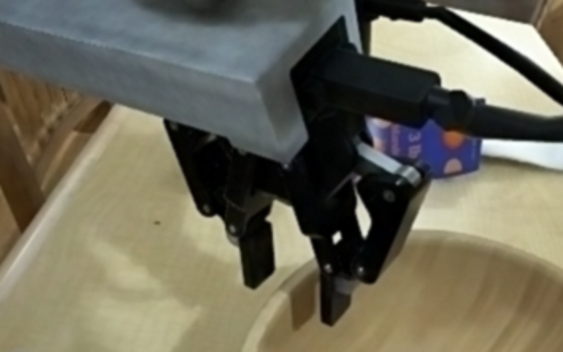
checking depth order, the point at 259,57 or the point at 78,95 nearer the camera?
the point at 259,57

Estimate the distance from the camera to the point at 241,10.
11.1 centimetres.

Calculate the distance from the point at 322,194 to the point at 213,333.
About 23.3 centimetres.

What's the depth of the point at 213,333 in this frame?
Estimated at 41.1 centimetres.

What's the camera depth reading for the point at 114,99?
Roughly 13.5 centimetres from the viewpoint.

